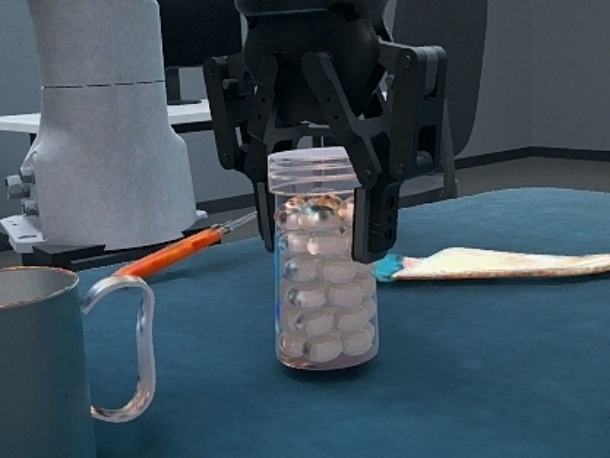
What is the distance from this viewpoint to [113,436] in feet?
1.318

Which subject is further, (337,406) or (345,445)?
(337,406)

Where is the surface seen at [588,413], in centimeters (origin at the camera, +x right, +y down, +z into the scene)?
(12.5, 8.1, 39.7)

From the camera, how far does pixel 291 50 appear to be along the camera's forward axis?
1.438 ft

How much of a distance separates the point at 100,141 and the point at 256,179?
13.81 inches

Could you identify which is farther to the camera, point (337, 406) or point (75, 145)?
point (75, 145)

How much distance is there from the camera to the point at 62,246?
30.91 inches

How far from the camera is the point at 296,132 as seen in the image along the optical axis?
47.1 cm

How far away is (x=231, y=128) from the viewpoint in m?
0.476

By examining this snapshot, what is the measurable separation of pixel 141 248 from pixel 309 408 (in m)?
0.416

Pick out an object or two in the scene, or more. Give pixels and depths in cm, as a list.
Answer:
- metal cup (3, 325): 31.9 cm
- ladle (135, 268): 66.2 cm

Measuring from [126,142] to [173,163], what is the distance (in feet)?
0.192

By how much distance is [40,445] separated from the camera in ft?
1.083

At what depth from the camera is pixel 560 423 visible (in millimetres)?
388

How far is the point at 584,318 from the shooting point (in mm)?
531

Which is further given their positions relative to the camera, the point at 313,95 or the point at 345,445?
the point at 313,95

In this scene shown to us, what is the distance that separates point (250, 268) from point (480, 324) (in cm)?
22.3

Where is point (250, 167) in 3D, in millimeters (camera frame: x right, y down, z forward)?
(-28, -32, 467)
